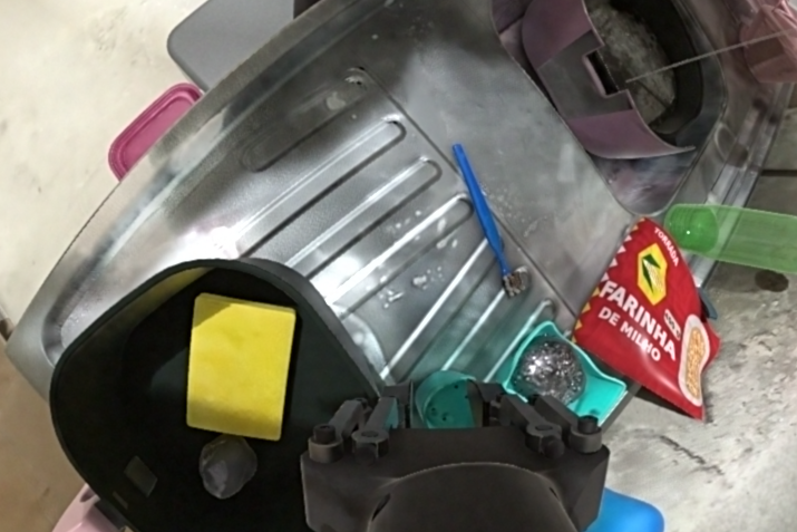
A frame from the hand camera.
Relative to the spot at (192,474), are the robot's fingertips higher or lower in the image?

higher

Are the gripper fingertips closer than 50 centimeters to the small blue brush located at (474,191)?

yes

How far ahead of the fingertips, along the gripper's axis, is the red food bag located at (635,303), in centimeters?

around 16.5 centimeters

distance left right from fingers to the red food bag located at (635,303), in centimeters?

right by 21.6 centimeters

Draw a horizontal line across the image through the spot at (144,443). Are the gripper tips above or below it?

above

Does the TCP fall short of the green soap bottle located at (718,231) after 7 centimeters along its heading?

yes

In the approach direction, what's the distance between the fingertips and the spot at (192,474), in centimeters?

around 9.6 centimeters

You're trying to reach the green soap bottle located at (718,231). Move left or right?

right

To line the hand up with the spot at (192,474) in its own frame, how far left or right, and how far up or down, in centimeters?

left by 22.7 centimeters, down by 13.7 centimeters

